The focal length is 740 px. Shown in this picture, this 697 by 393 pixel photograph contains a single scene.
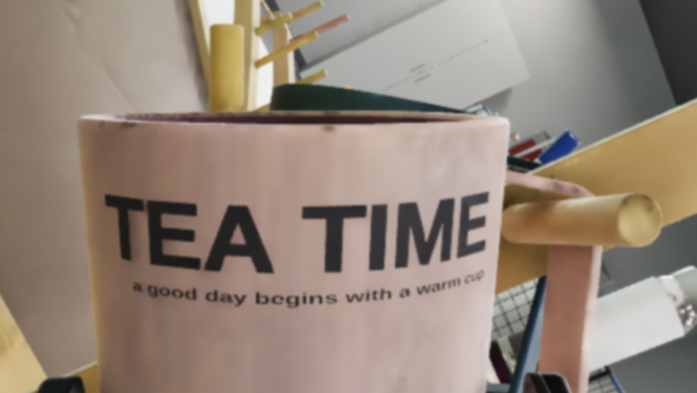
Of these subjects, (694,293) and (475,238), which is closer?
(475,238)

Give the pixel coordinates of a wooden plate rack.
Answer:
[252,64]

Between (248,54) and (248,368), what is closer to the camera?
(248,368)

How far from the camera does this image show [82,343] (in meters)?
0.367

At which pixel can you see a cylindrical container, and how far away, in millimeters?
[631, 309], 676 millimeters

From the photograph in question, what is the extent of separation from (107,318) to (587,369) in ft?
0.351

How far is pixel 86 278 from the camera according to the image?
1.300ft

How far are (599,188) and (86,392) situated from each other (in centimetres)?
15.1

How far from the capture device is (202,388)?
0.121 metres

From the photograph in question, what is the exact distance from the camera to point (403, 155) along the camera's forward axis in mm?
117

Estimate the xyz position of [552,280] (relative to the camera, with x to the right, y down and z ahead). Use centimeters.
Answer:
(4.9, 2.0, 18.2)

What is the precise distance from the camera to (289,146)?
0.112 meters

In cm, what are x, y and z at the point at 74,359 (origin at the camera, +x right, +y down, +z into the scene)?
(-13.3, 7.9, 35.5)

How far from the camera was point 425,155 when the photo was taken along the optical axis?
0.119 meters

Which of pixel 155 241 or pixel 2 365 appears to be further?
pixel 2 365

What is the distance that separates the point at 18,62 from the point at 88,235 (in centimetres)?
33.4

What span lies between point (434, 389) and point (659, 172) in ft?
0.302

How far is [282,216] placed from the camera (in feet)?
0.375

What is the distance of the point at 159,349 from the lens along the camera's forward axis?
123 millimetres
